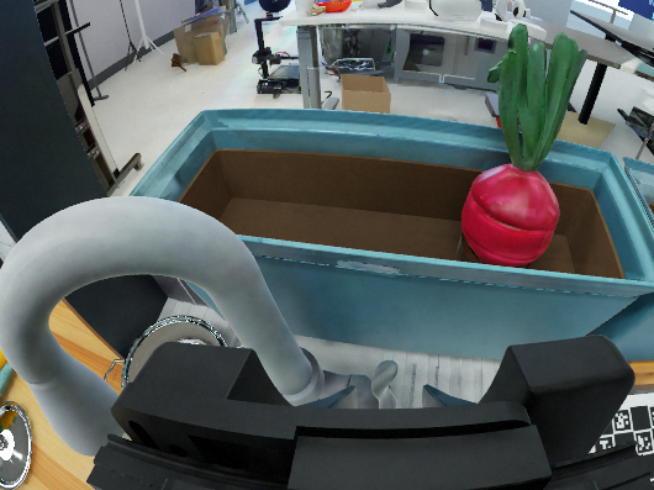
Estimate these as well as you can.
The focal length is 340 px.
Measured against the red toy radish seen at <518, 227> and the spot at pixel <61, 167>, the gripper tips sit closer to the red toy radish seen at <518, 227>.
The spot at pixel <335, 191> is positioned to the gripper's left.
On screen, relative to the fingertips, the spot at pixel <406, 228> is higher.
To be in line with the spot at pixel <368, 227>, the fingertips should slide 13 millimeters to the left.
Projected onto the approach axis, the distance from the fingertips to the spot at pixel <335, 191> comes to 97 millimeters.
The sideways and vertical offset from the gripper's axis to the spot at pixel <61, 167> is 209 millimeters to the left and 108 millimeters up.
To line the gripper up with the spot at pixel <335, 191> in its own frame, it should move 35 millimeters to the left and 66 millimeters up.
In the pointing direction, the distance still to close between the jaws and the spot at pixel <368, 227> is 86 millimeters.
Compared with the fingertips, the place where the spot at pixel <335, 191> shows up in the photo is higher.
